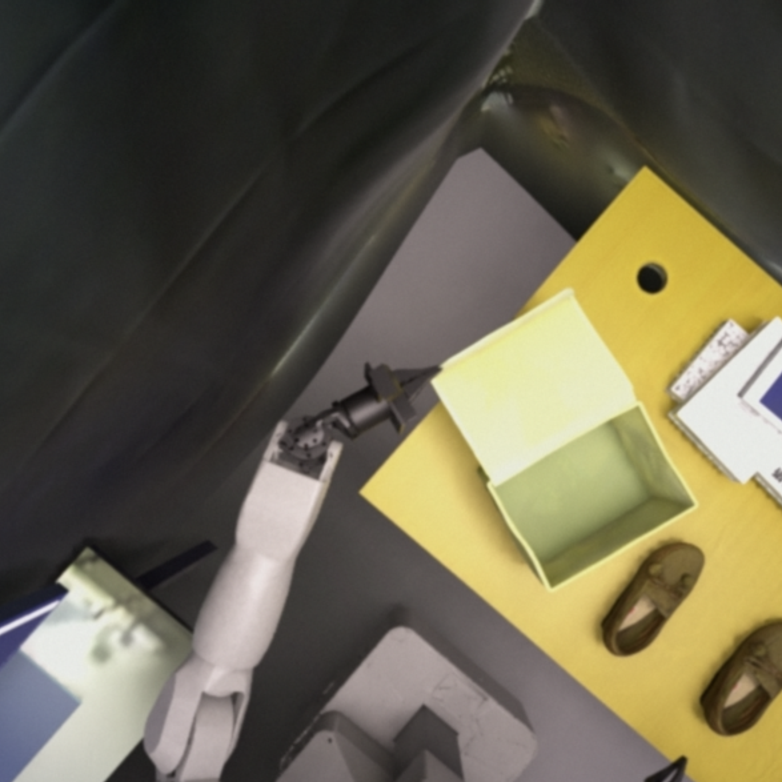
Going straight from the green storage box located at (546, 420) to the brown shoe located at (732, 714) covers six hundred forty-four millimetres.
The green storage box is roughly two hundred sixty-five millimetres across.
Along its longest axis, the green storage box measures three hundred ninety-five millimetres.
